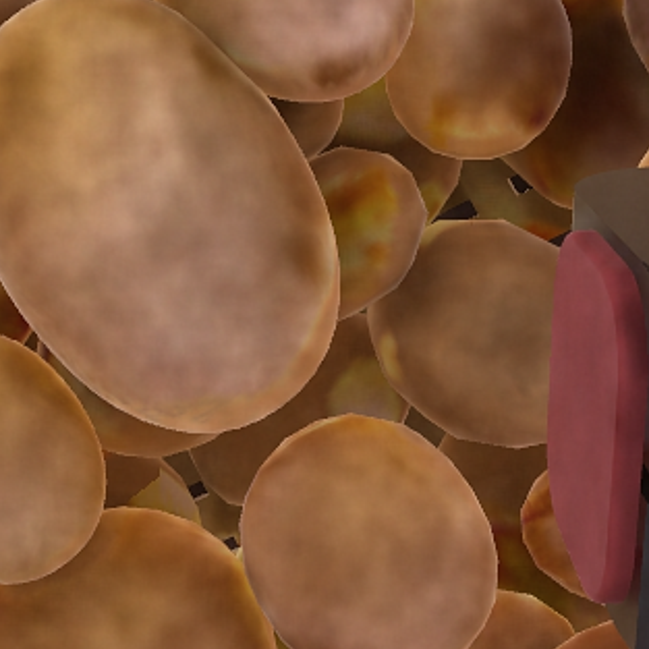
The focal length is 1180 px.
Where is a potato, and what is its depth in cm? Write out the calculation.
Position in the image: (210, 303)
Edge pixels: (21, 8), (273, 411)
Size in pixels = sqrt((273 - 21)^2 + (411 - 8)^2) = 475 px
Actual size: about 7.7 cm
Depth = focal length * actual size / size in pixels = 1180 * 7.7 / 475 = 19.1 cm
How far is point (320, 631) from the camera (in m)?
0.205
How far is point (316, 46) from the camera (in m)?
0.179
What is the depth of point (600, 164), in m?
0.242
